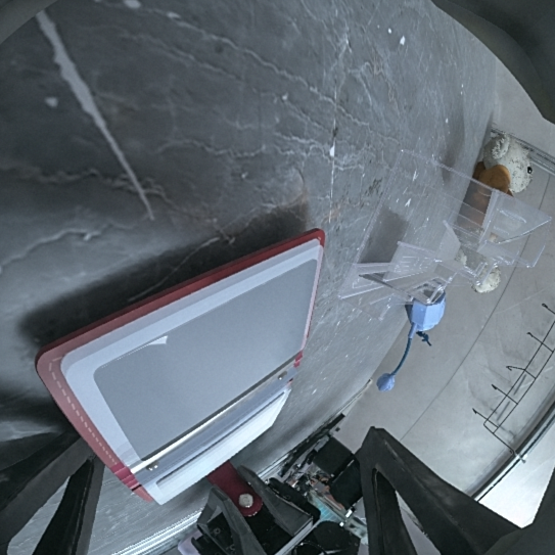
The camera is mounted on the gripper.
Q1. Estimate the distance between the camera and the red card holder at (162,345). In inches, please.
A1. 2.9 in

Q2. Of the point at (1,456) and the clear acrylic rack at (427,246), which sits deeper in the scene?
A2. the clear acrylic rack at (427,246)

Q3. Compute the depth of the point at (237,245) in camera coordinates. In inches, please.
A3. 3.9 in

